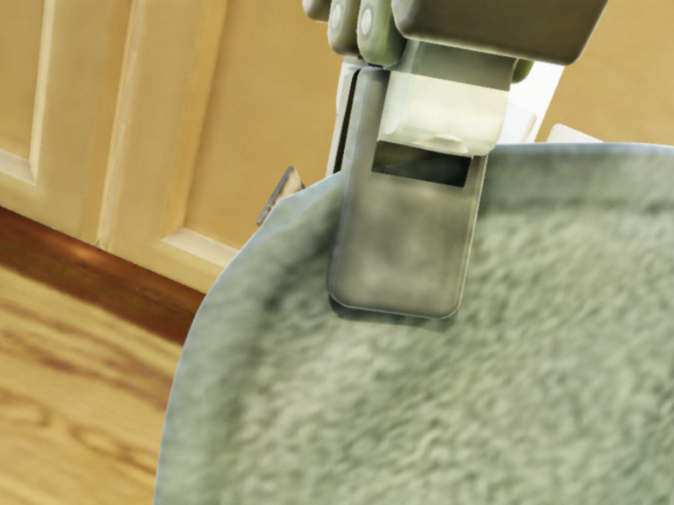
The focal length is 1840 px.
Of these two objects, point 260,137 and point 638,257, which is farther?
point 260,137

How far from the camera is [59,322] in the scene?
1.454 m

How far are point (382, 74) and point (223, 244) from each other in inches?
39.85

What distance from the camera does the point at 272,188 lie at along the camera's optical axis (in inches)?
48.45

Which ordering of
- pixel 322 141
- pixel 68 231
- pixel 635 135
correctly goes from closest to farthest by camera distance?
pixel 635 135
pixel 322 141
pixel 68 231

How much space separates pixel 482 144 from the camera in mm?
278

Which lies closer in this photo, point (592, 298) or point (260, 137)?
point (592, 298)

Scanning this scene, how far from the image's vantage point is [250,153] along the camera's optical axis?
3.981 ft

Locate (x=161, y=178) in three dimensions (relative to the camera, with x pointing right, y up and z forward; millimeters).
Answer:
(-119, 50, 1248)

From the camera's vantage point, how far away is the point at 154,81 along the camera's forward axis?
1181 millimetres

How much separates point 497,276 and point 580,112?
0.798 m

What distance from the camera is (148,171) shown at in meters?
1.247

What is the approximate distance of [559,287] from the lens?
0.302m

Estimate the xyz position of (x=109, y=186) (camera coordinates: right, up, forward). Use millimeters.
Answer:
(-159, 46, 1285)

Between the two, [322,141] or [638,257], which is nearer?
[638,257]

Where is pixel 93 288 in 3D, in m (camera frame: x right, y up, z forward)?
(-0.196, -0.029, 1.479)

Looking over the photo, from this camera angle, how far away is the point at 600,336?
0.996 ft

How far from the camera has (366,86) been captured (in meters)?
0.284

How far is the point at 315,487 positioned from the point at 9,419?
1128mm

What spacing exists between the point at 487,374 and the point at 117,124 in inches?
37.66

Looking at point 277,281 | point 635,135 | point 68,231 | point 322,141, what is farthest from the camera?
point 68,231

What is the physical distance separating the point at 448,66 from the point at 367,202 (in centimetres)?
2.7

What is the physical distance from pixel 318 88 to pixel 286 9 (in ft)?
0.204
